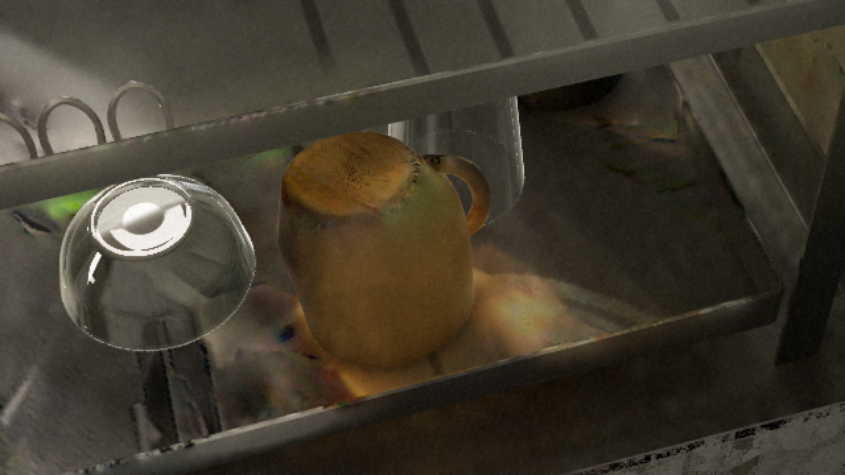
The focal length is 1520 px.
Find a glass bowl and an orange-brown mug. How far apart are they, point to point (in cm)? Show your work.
Glass bowl: at (181, 288), depth ≈ 70.0 cm
Orange-brown mug: at (341, 201), depth ≈ 65.8 cm
Gap in the image plane ≈ 8.5 cm
Depth gap = 70.0 - 65.8 = 4.2 cm
Straight-line distance = sqrt(gap in the image plane^2 + depth gap^2) = sqrt(8.5^2 + 4.2^2) = 9.5 cm
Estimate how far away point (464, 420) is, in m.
0.72
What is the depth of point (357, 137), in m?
0.68
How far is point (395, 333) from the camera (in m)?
0.69
